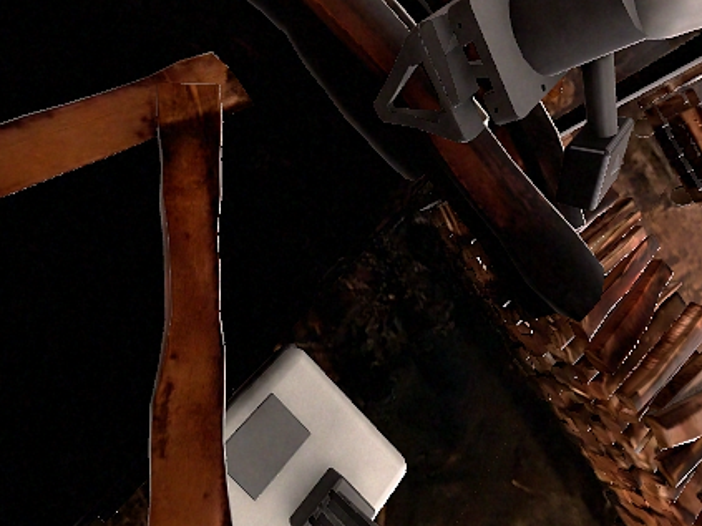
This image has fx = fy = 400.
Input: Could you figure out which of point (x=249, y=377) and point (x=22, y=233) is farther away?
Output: point (x=249, y=377)
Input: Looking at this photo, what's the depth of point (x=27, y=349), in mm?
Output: 333 mm
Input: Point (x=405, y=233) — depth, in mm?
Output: 1481 mm
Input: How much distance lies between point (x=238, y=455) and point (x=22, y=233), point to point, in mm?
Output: 774 mm
